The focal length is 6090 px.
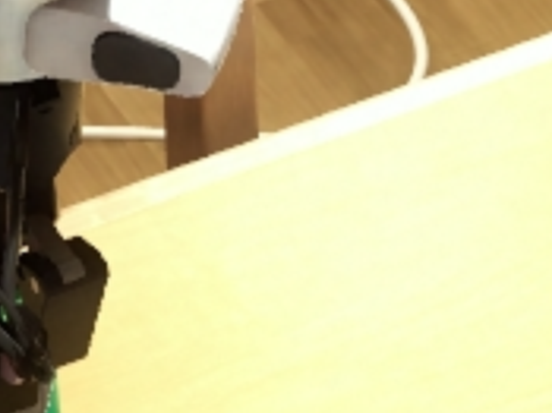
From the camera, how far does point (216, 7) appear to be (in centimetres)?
213.1

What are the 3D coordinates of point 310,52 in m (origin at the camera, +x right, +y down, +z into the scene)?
(0.022, -0.098, 3.880)

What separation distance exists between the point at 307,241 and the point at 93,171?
3.740 feet

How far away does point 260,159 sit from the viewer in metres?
2.692

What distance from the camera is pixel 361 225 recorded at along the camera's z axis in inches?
104.99

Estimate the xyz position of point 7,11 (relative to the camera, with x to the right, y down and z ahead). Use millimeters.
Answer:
(-93, -68, 2104)

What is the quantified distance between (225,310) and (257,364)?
34 millimetres

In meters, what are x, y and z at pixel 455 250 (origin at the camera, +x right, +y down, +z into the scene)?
(0.079, 0.019, 2.659)

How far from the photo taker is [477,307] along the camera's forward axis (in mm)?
2635

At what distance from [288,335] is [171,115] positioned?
198 mm

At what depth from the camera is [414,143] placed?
2705 millimetres

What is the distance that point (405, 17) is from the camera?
389.8cm

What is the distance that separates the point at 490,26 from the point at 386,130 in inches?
47.38

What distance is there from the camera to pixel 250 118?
2766mm

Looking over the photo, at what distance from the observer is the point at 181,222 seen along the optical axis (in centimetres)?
266.1

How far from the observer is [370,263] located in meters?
2.650
